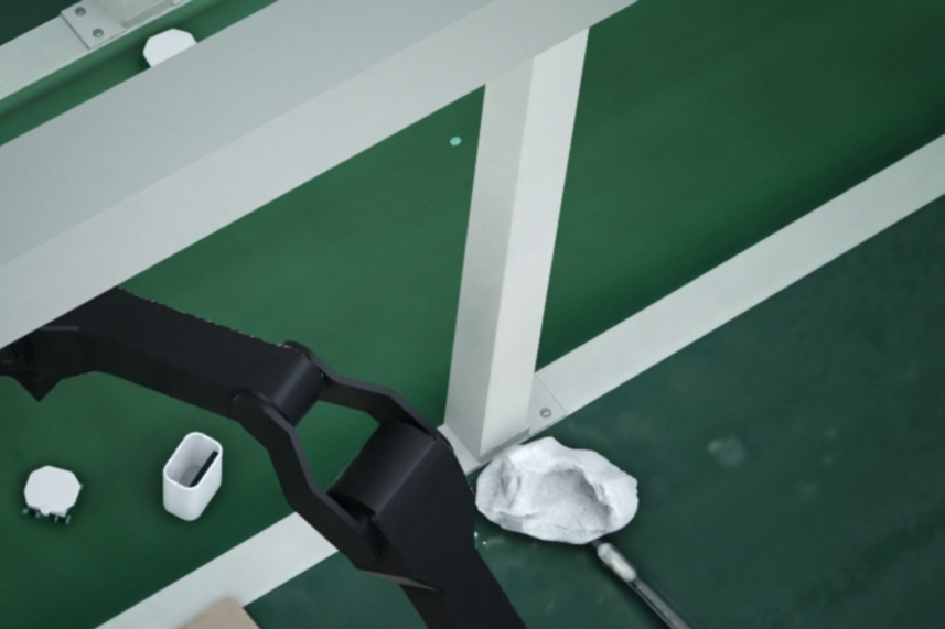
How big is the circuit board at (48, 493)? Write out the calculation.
True size ≈ 3.6 cm
Edge pixels: (25, 487), (77, 501)
Size in pixels = √((77 − 25)² + (501 − 487)²) = 54 px
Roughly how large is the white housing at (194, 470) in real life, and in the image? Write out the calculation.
True size ≈ 5.9 cm
Edge pixels: (168, 511), (215, 440)
Size in pixels = √((215 − 168)² + (511 − 440)²) = 85 px
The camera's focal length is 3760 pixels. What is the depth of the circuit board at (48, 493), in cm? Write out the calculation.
Depth = focal length × true size / size in pixels = 3760 × 3.6 / 54 = 250.7 cm
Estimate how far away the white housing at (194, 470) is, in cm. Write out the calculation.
Depth = focal length × true size / size in pixels = 3760 × 5.9 / 85 = 261.0 cm
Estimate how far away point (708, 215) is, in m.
2.659
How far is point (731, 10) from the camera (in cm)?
275.9
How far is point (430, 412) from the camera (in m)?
2.559
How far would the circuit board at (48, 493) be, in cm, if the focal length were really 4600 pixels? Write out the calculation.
Depth = focal length × true size / size in pixels = 4600 × 3.6 / 54 = 306.7 cm
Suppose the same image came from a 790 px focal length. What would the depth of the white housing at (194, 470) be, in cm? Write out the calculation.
Depth = focal length × true size / size in pixels = 790 × 5.9 / 85 = 54.8 cm
